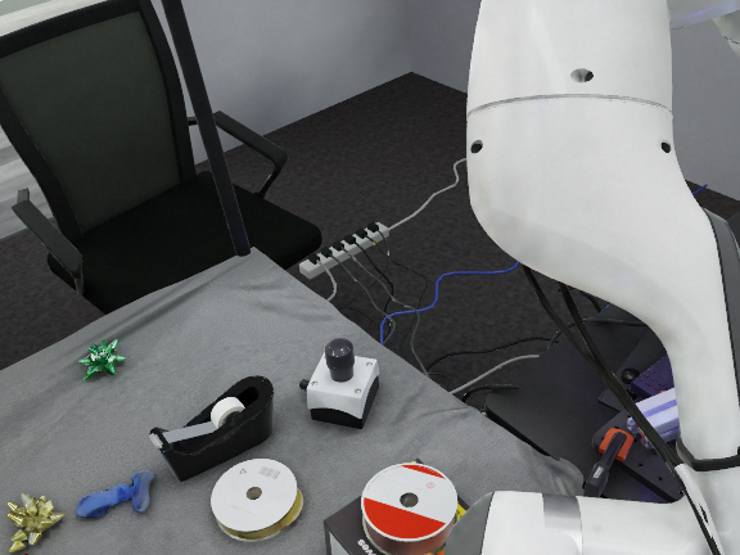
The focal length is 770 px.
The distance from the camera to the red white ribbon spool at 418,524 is 76 centimeters.
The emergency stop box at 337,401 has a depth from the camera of 96 centimeters.
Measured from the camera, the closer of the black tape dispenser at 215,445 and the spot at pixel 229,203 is the black tape dispenser at 215,445.
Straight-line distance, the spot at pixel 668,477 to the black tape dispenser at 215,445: 52 centimeters.
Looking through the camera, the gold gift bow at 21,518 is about 88 centimeters away.
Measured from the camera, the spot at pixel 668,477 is 88 centimeters away.
